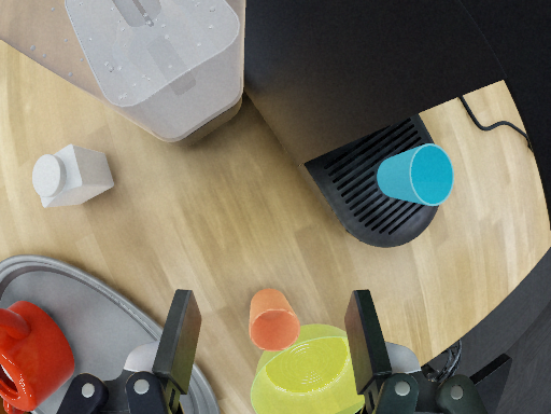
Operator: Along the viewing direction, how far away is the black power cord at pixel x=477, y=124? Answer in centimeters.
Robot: The camera is 24.5 centimeters from the black power cord at pixel x=477, y=124.
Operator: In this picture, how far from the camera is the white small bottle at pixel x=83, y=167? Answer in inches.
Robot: That's 6.3 inches.
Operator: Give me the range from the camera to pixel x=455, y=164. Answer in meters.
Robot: Approximately 0.247 meters.
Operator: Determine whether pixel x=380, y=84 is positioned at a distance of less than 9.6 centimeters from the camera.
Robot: Yes.
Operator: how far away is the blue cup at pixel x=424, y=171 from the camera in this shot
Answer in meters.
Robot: The depth is 0.185 meters.
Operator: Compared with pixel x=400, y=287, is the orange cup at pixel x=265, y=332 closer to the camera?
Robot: Yes.
